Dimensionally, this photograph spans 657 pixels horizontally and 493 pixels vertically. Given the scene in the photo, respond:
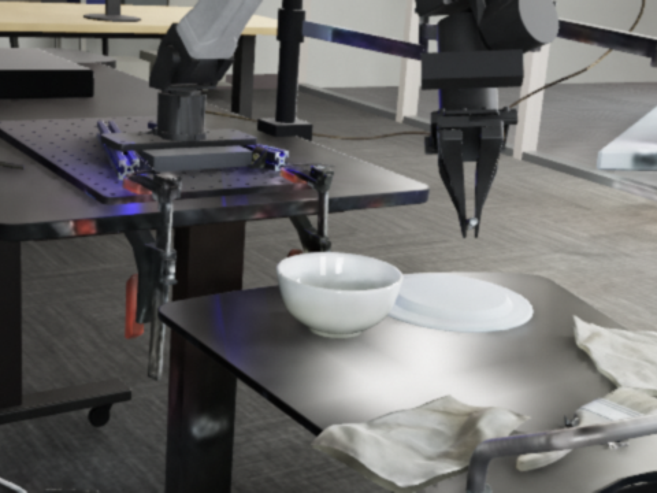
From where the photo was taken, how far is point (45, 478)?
7.202 ft

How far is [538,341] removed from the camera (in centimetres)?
115.8

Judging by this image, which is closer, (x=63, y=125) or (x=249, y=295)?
(x=249, y=295)

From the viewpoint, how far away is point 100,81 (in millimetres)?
2147

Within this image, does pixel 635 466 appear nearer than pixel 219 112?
Yes

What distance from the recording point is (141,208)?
125.0 centimetres

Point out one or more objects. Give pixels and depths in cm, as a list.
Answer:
- wrinkled paper (652, 352): 113.3 cm
- white bowl (316, 282): 118.7 cm
- white plate (492, 310): 120.7 cm

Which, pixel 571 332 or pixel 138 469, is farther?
pixel 138 469

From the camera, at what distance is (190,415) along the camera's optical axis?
1439mm

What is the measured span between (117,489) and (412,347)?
4.036ft

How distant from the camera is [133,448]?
234.3 cm

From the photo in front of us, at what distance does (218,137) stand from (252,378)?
53.0 cm

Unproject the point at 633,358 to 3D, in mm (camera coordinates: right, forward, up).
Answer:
(314, 1115, -115)

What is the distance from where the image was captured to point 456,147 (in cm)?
100.4

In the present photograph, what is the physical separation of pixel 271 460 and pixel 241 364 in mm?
1336

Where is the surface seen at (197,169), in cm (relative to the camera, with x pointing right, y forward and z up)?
(-16.7, 140.0, 9.9)

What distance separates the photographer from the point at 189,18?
1354 mm

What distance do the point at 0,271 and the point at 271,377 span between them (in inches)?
51.70
